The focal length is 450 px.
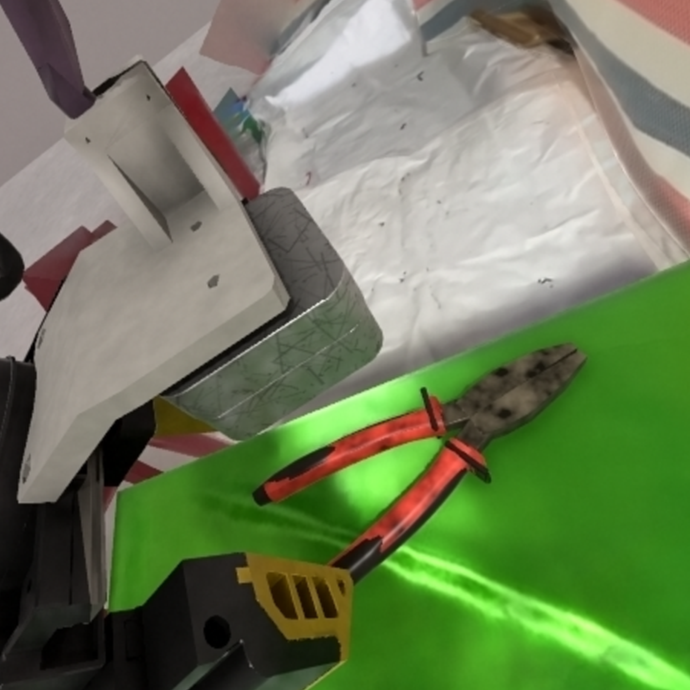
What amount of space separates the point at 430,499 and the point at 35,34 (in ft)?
0.641

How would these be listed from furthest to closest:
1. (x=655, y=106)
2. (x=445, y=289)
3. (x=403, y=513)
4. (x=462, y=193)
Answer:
(x=462, y=193)
(x=445, y=289)
(x=655, y=106)
(x=403, y=513)

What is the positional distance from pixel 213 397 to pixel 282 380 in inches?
0.52

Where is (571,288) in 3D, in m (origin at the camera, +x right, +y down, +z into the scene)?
(0.347, -0.087, 0.693)

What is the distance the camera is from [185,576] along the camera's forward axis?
0.093 m

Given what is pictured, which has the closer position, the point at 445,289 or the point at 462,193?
the point at 445,289

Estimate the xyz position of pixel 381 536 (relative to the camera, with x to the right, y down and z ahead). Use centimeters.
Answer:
(1.6, 8.3, 19.6)

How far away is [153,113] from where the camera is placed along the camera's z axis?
83mm

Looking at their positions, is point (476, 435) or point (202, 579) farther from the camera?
point (476, 435)

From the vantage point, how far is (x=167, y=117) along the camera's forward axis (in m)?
0.083

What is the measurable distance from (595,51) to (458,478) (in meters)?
0.808

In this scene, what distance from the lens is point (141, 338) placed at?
76mm

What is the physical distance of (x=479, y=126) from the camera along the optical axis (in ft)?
3.111

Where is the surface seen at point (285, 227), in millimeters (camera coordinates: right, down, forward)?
(-12, -24, 91)

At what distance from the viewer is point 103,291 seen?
9.1cm

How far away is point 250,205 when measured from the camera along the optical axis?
0.101m

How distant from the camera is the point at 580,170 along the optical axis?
30.94 inches

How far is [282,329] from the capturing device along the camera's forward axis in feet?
0.249

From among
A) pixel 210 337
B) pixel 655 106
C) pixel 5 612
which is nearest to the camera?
pixel 210 337

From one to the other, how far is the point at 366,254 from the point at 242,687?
87.1cm

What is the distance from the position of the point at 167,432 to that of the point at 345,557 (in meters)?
0.094

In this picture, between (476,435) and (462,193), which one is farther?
(462,193)

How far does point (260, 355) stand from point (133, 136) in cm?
5.0
